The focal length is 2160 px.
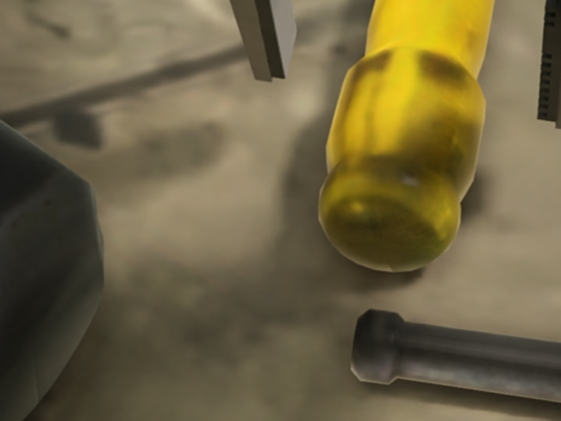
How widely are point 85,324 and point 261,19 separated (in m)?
0.07

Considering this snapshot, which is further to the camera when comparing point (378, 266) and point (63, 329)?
point (378, 266)

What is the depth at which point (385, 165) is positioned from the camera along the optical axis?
0.43 m

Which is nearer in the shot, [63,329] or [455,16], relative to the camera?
[63,329]

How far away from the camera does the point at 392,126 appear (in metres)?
0.44

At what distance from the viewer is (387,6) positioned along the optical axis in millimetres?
469

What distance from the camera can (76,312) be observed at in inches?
16.40

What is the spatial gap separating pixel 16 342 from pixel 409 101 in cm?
9.9

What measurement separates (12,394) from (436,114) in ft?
0.34

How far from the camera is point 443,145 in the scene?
1.444ft

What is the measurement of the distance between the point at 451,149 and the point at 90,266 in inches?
3.18

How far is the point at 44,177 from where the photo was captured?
1.297 feet

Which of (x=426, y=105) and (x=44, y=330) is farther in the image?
(x=426, y=105)

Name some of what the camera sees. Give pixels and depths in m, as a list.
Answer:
- screwdriver (378, 190): 0.431 m

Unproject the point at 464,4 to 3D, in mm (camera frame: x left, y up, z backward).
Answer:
(-40, 45, -467)

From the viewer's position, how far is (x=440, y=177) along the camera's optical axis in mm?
435

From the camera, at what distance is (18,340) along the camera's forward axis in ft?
1.30

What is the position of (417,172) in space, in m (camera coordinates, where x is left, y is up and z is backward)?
(-0.027, 0.008, -0.433)
